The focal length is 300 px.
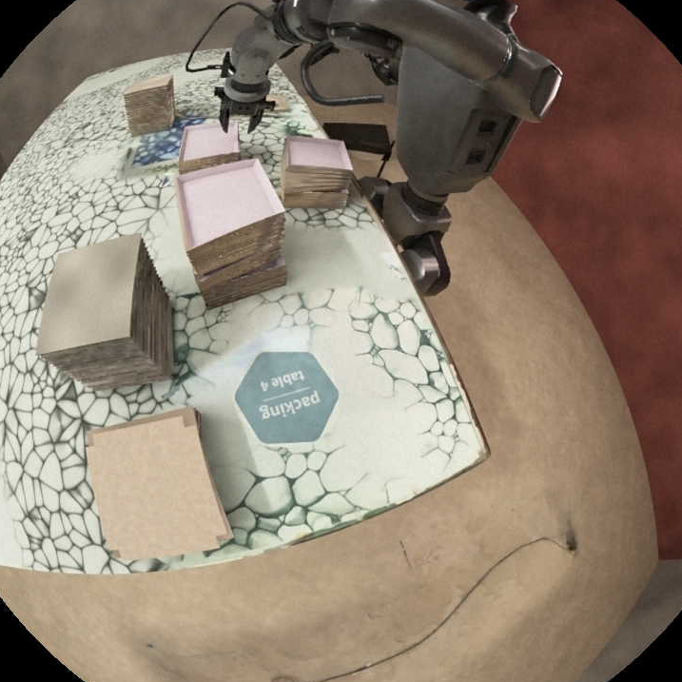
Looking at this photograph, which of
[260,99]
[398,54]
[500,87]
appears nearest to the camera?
[500,87]

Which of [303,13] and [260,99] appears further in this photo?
[260,99]

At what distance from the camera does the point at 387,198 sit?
1.843 feet

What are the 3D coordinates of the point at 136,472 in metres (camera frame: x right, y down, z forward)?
(-0.181, 0.116, 0.202)

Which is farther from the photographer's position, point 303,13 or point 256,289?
point 256,289

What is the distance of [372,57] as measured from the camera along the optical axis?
1.418 ft

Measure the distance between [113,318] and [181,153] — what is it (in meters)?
0.34

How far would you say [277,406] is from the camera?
0.30m

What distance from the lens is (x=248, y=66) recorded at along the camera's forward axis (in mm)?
228

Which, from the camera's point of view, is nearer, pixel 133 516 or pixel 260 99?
pixel 133 516

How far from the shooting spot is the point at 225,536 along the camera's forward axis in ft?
0.66

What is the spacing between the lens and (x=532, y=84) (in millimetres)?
163

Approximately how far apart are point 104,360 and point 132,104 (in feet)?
1.95

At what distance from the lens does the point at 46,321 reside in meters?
0.16

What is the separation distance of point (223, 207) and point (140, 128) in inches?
19.95

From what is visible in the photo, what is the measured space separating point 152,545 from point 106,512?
2.10 inches

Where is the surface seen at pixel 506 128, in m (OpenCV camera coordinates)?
(0.234, -0.301, 0.301)

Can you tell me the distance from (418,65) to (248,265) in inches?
14.14

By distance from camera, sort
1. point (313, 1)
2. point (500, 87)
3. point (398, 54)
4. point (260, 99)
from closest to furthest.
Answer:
point (313, 1)
point (500, 87)
point (260, 99)
point (398, 54)

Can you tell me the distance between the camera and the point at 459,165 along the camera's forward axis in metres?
0.36

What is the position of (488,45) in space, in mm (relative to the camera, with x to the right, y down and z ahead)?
(119, -241, 134)

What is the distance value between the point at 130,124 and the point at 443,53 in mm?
655

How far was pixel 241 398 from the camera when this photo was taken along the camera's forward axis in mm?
296
